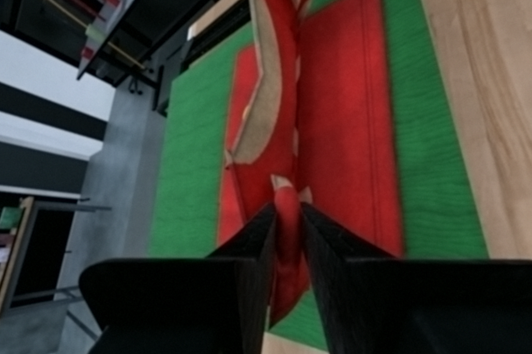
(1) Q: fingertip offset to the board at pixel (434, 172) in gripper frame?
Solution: It needs 116mm right, 6mm up and 52mm forward.
